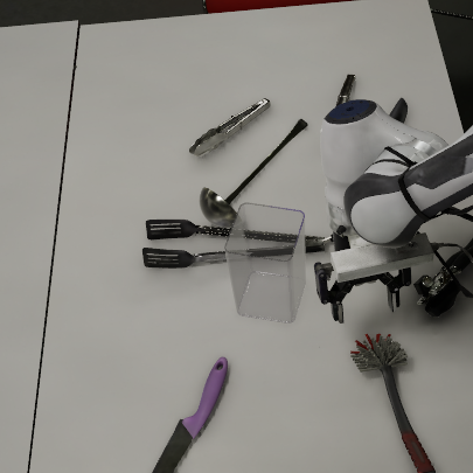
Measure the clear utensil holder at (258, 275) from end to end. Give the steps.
Actual span ≈ 18.8 cm
Opposite edges: (265, 205), (265, 320)
Apparent span = 320 − 205 = 115 px
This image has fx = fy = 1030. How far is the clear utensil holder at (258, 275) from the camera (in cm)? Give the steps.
Depth = focal length × actual span ÷ apparent span = 1030 × 18.8 ÷ 115 = 168.4 cm
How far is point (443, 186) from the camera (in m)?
1.187
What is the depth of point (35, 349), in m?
1.658
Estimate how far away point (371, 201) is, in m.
1.237
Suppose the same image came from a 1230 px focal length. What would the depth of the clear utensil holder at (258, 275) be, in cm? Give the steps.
Depth = focal length × actual span ÷ apparent span = 1230 × 18.8 ÷ 115 = 201.1 cm
